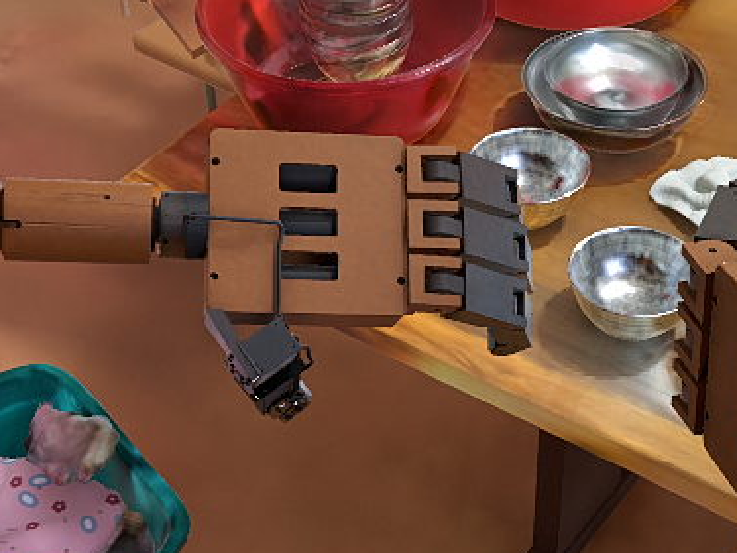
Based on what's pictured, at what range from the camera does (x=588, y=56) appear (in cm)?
155.1

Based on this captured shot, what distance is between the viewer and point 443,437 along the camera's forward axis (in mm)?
2207

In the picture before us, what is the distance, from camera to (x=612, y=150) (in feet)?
4.808

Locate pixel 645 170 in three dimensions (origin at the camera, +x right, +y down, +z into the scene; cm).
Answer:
(27.9, -10.7, 147.6)

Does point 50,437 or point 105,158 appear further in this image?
point 105,158

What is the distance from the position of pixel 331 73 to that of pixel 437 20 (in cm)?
13.2

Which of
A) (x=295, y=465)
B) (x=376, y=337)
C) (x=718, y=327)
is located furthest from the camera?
(x=295, y=465)

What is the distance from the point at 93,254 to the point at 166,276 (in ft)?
5.327

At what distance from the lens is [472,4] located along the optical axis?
60.54 inches

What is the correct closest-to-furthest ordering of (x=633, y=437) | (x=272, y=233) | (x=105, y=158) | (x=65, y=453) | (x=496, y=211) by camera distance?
(x=272, y=233) → (x=496, y=211) → (x=633, y=437) → (x=65, y=453) → (x=105, y=158)

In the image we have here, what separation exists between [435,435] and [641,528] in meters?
0.338

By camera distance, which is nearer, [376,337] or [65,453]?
[376,337]

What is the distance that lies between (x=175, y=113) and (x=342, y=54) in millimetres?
1369

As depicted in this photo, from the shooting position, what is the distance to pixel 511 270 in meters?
0.976

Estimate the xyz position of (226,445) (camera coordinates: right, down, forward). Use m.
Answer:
(-0.213, 0.254, 2.212)

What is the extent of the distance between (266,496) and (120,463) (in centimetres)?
45.9

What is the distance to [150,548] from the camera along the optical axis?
1.670 m

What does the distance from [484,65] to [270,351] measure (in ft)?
2.695

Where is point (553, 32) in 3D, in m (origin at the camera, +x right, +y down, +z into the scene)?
(0.210, -0.277, 1.670)

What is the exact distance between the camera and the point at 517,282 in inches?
38.04

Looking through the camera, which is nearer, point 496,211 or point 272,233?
point 272,233

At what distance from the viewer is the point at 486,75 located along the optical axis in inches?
63.44

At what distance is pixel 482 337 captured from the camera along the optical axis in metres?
1.308
